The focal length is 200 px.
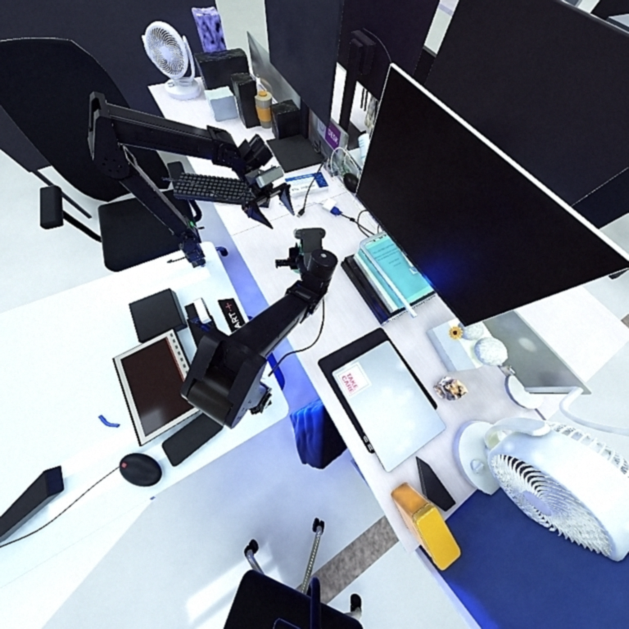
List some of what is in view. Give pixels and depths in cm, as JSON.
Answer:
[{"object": "laptop", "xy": [368, 382], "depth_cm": 64.4}, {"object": "orange container", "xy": [406, 504], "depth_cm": 49.7}, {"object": "black slab", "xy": [198, 432], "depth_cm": 61.5}, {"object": "black book", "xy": [361, 276], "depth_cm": 75.0}, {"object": "screen", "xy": [160, 356], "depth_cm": 66.0}, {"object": "white fan", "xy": [595, 494], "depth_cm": 35.0}]

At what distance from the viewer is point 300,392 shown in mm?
1337

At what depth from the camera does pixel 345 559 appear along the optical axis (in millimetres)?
1064

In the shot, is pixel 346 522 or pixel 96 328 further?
pixel 346 522

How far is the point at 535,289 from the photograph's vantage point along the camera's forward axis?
38.0cm

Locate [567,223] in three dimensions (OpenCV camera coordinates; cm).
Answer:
(38.3, -13.8, 30.6)

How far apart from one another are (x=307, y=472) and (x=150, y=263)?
4.412 ft

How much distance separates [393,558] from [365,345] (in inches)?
50.23

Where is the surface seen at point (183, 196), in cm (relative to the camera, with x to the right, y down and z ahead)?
(-56.0, -50.8, 86.8)

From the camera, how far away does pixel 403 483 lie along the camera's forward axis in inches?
22.48

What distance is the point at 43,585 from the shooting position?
1.628 ft

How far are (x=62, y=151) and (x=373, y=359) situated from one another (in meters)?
1.647

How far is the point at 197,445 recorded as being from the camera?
603 mm

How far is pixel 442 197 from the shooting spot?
0.448 meters

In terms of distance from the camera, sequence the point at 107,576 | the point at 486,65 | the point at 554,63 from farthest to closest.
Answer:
the point at 107,576 > the point at 486,65 > the point at 554,63

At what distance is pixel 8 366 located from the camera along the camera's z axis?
65.7cm

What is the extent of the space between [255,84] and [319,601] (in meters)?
2.065

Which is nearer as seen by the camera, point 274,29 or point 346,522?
point 274,29
